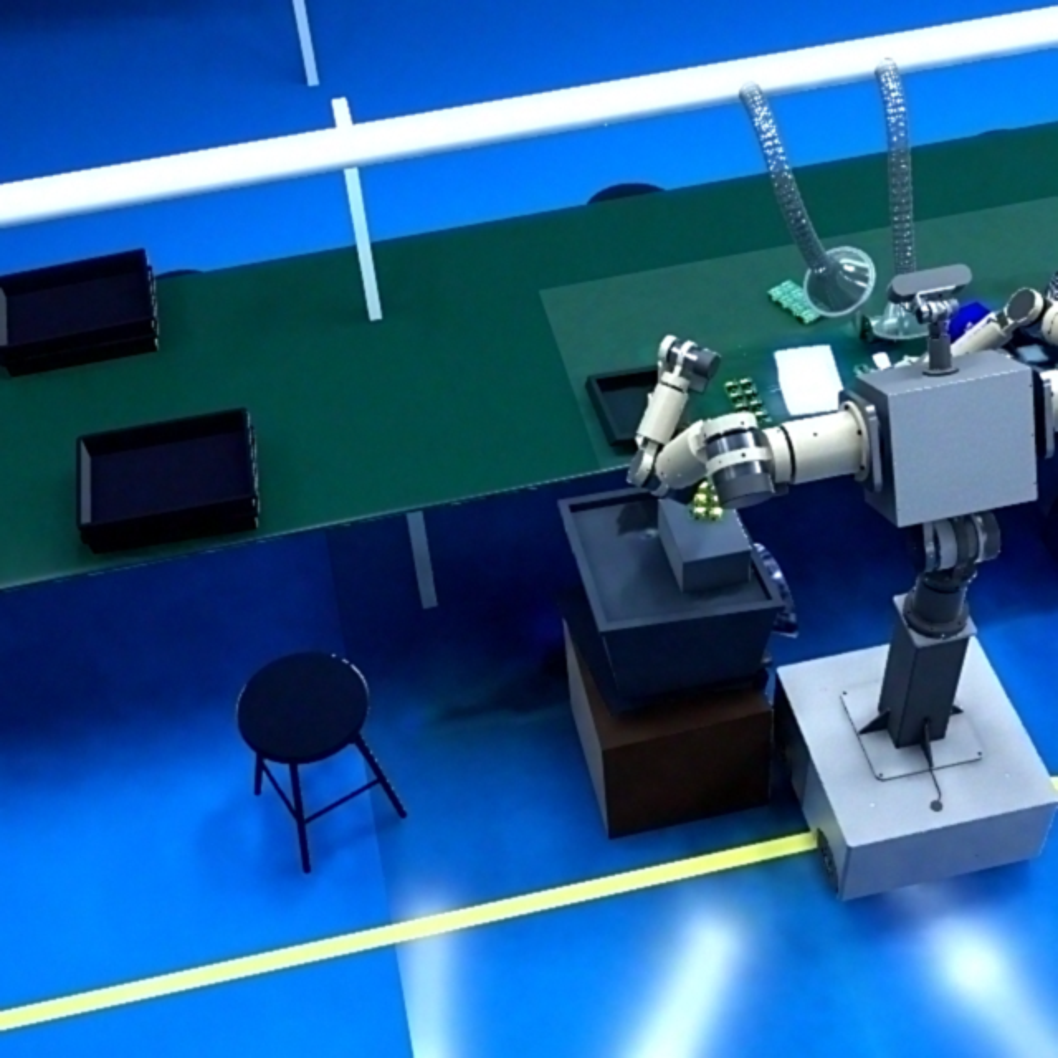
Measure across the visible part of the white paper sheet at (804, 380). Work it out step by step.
Physical span ≈ 14.5 cm
Opposite edges: (780, 385), (837, 375)
Span in the image = √((837 - 780)² + (385 - 375)²) = 58 px
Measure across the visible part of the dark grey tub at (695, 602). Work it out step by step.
Physical span ≈ 43.5 cm
Opposite edges: (590, 608), (766, 552)
Span in the image = √((766 - 590)² + (608 - 552)²) = 185 px
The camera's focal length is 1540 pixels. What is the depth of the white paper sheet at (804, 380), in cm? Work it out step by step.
Distance from the camera = focal length · physical span / span in the image = 1540 · 14.5 / 58 = 385.0 cm
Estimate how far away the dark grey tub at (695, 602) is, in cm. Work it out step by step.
Distance from the camera = focal length · physical span / span in the image = 1540 · 43.5 / 185 = 362.1 cm
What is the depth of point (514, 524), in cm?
445.9
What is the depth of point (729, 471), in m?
2.919
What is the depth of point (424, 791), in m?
3.870
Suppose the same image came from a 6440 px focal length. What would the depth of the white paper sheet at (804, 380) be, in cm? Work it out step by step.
Distance from the camera = focal length · physical span / span in the image = 6440 · 14.5 / 58 = 1610.0 cm
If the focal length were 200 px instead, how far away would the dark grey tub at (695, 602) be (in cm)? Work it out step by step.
Distance from the camera = focal length · physical span / span in the image = 200 · 43.5 / 185 = 47.0 cm
